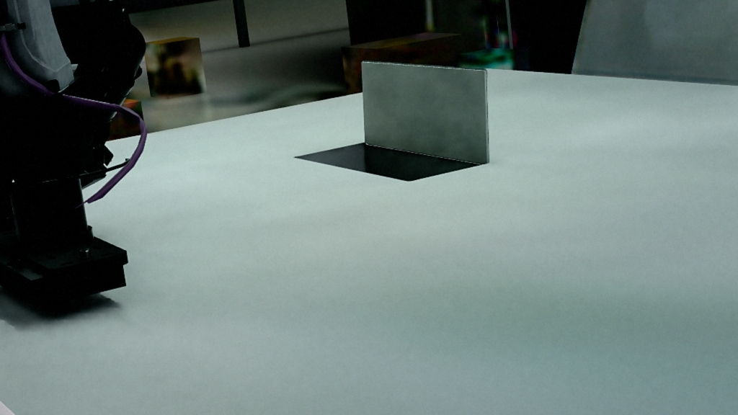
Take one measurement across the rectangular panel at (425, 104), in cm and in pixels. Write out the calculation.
True size ≈ 11.4 cm
Edges: (422, 154), (428, 64)
Apparent size = sqrt((428 - 422)^2 + (154 - 64)^2) = 90 px
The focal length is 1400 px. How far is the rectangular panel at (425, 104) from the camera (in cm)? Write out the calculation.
Depth = focal length * true size / apparent size = 1400 * 11.4 / 90 = 177.3 cm
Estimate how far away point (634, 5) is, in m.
2.260
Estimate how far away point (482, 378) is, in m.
0.908
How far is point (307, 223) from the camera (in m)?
1.428
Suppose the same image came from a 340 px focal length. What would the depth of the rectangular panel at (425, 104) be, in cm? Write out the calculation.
Depth = focal length * true size / apparent size = 340 * 11.4 / 90 = 43.1 cm
